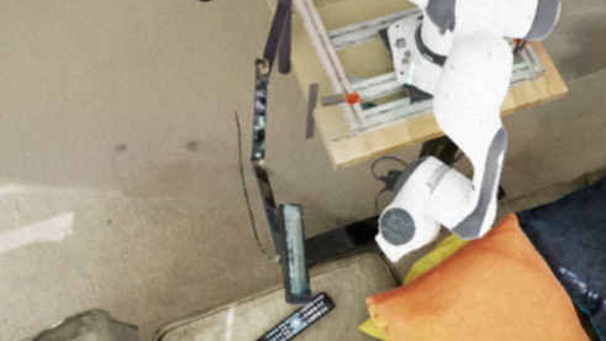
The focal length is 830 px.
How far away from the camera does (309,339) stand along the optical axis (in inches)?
75.97

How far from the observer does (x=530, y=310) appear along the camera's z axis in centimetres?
179.1

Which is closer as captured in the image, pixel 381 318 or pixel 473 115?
pixel 473 115

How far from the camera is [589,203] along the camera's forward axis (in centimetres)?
195.5

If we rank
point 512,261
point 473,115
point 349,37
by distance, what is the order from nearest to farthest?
point 473,115
point 512,261
point 349,37

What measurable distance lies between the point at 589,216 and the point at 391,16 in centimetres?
66.5

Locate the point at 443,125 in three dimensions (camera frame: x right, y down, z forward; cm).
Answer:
(23.2, -7.4, 135.2)

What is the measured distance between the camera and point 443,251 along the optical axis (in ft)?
6.388

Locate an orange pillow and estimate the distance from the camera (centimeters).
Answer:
(494,281), 179.7 centimeters

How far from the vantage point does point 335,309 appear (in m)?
1.964

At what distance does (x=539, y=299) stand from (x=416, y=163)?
51.0cm

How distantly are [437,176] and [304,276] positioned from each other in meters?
0.326

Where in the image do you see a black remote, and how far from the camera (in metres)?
[310, 313], 1.930 metres

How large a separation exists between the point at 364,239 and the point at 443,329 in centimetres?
71.7

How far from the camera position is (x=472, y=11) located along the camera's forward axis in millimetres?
1250

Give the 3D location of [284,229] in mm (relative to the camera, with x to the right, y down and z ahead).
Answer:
(-29, 95, 1372)

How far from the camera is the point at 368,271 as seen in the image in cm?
201.7

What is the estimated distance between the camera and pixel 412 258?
6.764ft
